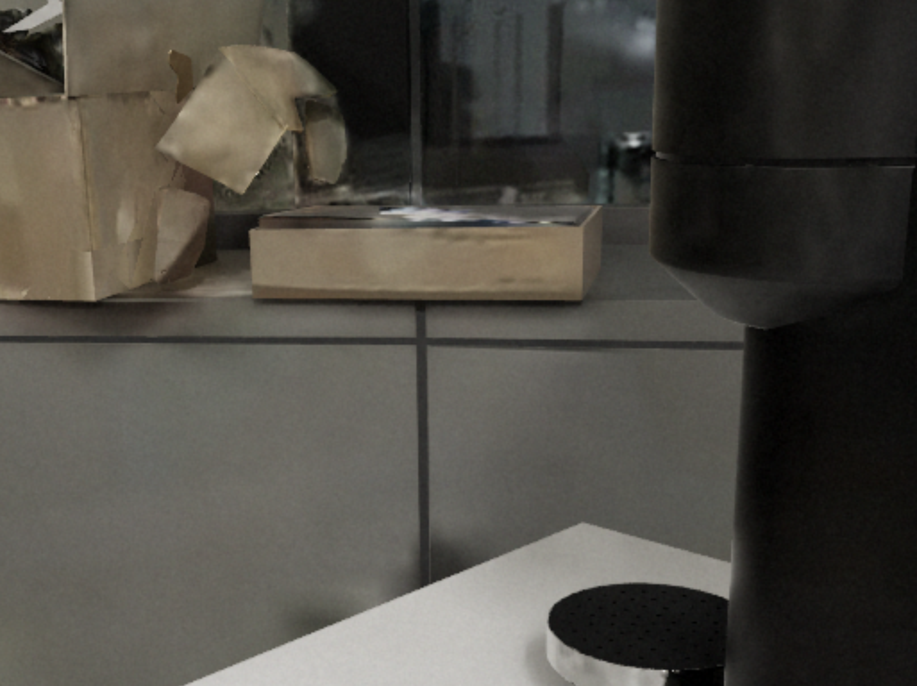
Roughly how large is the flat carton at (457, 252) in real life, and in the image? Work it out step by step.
Real size ≈ 34.5 cm
Opposite edges: (250, 252), (600, 252)
Size in pixels = 600 − 250 = 350 px
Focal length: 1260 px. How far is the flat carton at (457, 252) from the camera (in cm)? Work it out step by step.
Depth = focal length × real size / size in pixels = 1260 × 34.5 / 350 = 124.2 cm
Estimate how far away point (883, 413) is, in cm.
36.5
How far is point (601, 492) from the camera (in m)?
1.23
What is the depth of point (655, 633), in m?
0.53
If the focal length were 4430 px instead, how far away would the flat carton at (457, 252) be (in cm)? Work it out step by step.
Depth = focal length × real size / size in pixels = 4430 × 34.5 / 350 = 436.7 cm
